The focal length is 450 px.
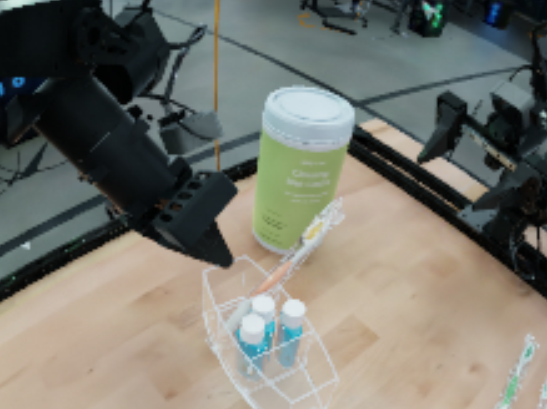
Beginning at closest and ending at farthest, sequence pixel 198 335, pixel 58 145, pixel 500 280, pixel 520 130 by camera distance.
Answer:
pixel 58 145
pixel 520 130
pixel 198 335
pixel 500 280

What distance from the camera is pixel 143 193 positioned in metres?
0.324

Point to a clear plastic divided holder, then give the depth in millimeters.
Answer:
(290,367), 450 millimeters

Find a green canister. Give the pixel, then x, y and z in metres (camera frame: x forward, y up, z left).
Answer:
[310, 138], at (0.495, 0.074, -0.040)

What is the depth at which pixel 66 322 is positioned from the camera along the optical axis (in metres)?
0.494

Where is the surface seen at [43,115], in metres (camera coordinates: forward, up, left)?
(0.281, 0.068, 0.157)

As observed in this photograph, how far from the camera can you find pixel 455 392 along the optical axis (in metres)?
0.467

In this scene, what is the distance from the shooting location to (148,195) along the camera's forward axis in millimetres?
326

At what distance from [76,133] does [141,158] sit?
0.052 meters

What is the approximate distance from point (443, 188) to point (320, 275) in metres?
0.325

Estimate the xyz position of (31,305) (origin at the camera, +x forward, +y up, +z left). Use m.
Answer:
(0.508, -0.113, 0.314)

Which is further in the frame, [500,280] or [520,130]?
[500,280]

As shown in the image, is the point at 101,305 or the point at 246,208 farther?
the point at 246,208

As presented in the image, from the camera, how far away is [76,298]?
525 millimetres

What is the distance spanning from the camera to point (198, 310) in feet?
1.734

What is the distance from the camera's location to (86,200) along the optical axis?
6.464ft

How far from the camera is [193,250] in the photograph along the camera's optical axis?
349 millimetres

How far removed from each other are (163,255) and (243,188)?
190 mm

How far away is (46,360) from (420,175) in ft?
2.225
